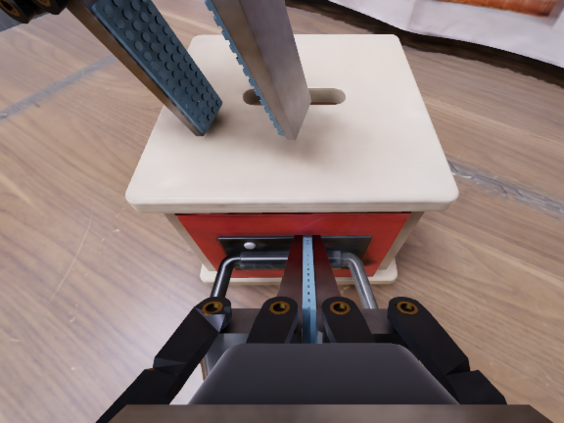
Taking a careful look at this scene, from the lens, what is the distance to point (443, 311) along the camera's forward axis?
19.2 centimetres

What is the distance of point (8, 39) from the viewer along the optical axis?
463mm

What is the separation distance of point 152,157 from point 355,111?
0.108 meters

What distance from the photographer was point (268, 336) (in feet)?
0.237

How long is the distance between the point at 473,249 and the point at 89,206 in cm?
34.1

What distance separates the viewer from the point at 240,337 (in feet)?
0.265

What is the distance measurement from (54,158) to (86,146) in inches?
1.23

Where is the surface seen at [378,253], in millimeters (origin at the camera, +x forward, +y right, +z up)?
(165, 60, -26)

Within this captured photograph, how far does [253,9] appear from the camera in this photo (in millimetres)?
78

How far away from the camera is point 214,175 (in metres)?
0.131

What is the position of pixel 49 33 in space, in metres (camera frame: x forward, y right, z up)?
(0.468, -0.362, 0.279)

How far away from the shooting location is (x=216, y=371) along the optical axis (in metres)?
0.027

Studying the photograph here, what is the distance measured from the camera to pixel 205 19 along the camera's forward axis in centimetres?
47.5

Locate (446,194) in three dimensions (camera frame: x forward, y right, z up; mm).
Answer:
(115, 73, 7)

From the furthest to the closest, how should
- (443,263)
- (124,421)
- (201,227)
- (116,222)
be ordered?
(116,222), (443,263), (201,227), (124,421)

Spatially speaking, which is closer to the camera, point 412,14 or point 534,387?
point 534,387

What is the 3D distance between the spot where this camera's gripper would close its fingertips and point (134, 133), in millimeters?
271

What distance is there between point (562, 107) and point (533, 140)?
3.32 inches

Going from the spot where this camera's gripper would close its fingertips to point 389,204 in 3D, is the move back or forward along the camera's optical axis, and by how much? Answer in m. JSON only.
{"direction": "back", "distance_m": 0.032}

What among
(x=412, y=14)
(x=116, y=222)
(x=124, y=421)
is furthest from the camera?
(x=412, y=14)

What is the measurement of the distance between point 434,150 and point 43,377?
0.275 meters

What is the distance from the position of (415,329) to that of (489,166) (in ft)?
0.886

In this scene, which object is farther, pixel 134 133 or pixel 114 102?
pixel 114 102

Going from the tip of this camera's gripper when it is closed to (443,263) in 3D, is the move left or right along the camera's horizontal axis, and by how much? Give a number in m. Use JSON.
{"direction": "right", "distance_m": 0.116}

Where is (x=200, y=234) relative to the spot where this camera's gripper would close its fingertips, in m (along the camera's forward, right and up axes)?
(0.002, -0.058, 0.012)

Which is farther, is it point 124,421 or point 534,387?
point 534,387

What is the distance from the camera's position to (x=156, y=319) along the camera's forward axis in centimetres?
20.8
